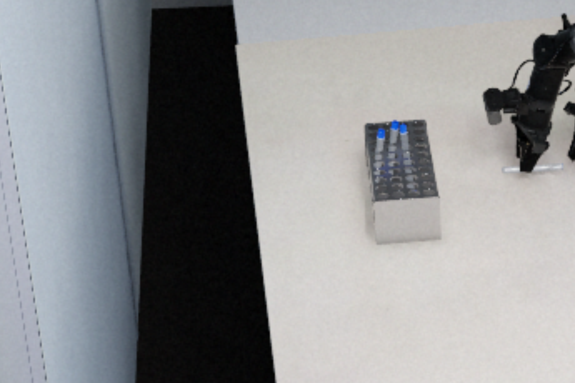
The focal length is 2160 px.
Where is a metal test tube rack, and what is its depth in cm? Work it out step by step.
Pixel: (422, 222)
Endpoints: (370, 185), (434, 177)
Apparent size = sqrt((434 - 370)^2 + (185 - 177)^2) = 64 px
Real size ≈ 11.1 cm
Depth = focal length * real size / apparent size = 2160 * 11.1 / 64 = 374.6 cm
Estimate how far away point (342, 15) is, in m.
4.453
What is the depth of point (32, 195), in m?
3.033
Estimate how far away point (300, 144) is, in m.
3.983
